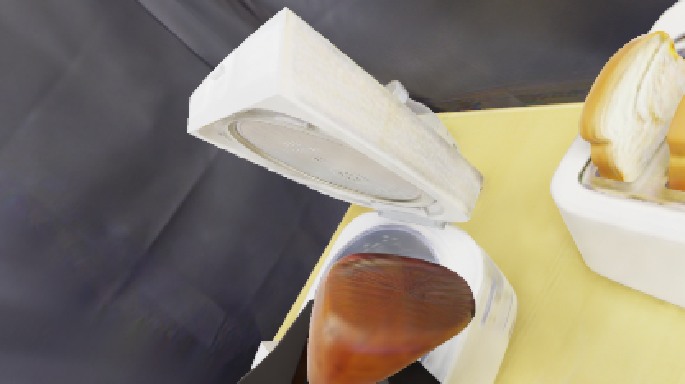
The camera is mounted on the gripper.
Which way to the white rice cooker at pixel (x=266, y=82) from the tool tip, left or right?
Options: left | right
left
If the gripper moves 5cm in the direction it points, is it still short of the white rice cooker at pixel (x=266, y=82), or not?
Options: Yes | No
Yes
